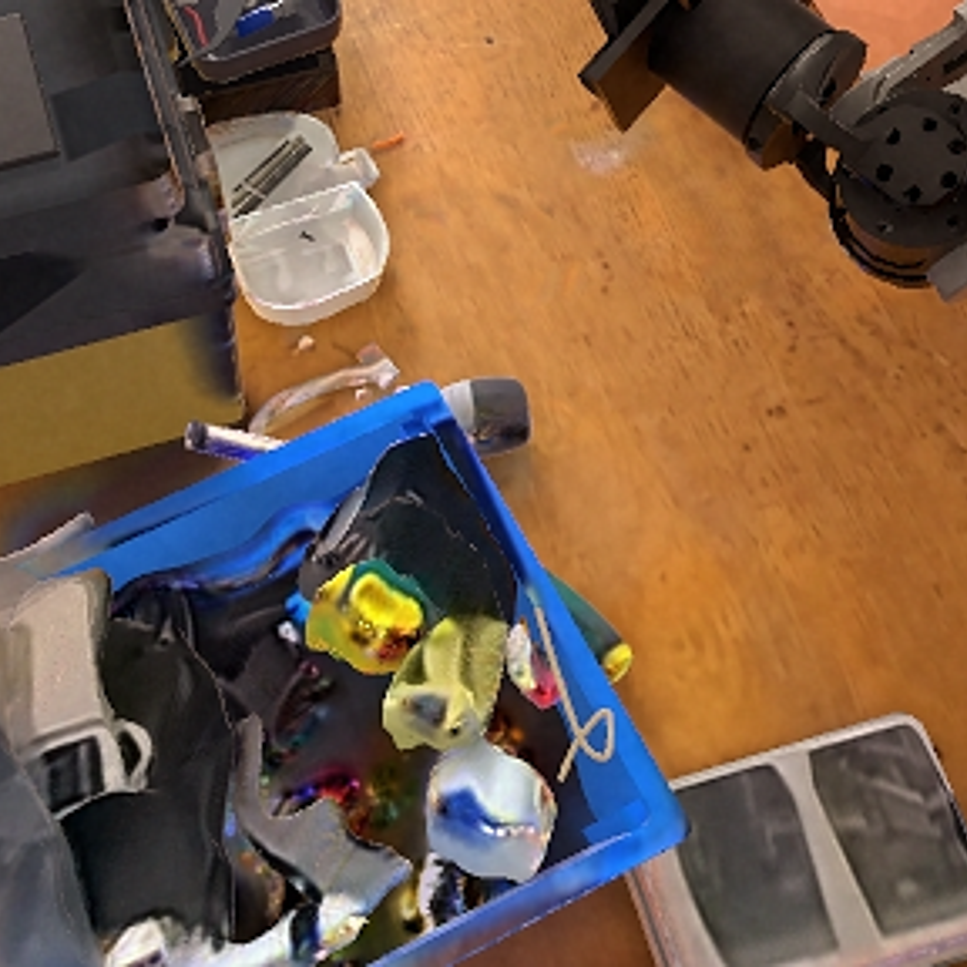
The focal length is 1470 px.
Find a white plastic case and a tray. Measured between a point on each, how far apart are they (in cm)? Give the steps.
White plastic case: at (360, 240), depth: about 75.9 cm
Tray: at (277, 41), depth: about 74.7 cm
Offset in the image plane: about 10.7 cm
Depth offset = 75.9 - 74.7 = 1.2 cm
Total distance = sqrt(offset in the image plane^2 + depth offset^2) = sqrt(10.7^2 + 1.2^2) = 10.8 cm
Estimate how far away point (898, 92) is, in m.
0.57
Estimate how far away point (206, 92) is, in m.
0.77
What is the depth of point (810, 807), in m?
0.61
